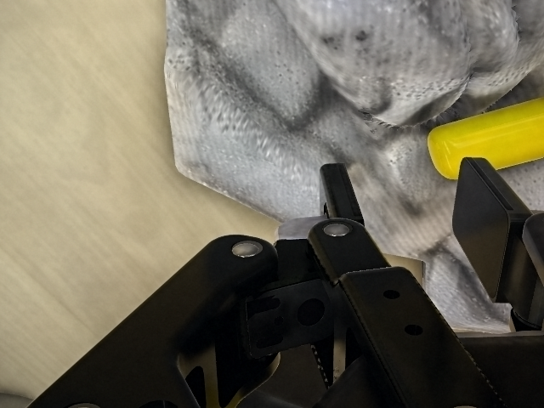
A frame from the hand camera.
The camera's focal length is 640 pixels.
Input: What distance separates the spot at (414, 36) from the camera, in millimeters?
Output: Approx. 185 mm.
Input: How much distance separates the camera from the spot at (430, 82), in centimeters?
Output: Approx. 20.5 cm.
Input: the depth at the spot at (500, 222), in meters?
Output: Approx. 0.139 m.
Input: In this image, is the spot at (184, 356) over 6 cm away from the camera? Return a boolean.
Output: True
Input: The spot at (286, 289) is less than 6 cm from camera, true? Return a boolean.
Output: False
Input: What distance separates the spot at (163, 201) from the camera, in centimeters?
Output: Approx. 27.2 cm.
